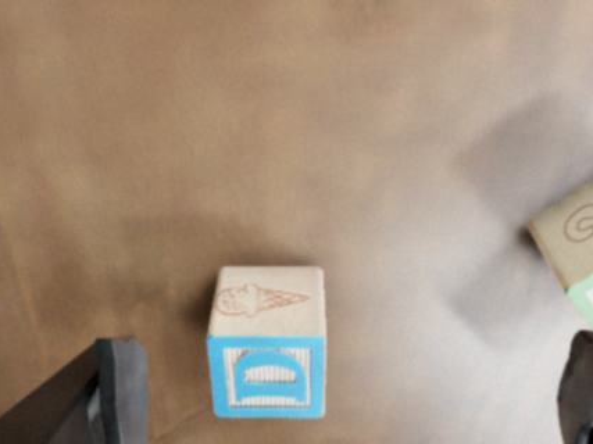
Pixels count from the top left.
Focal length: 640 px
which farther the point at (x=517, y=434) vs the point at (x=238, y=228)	point at (x=517, y=434)
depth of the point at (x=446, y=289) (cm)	18.7
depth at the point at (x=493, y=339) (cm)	19.8
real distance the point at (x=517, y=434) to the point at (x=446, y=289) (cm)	7.2
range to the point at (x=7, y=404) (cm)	21.5
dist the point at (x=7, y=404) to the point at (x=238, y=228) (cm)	10.9
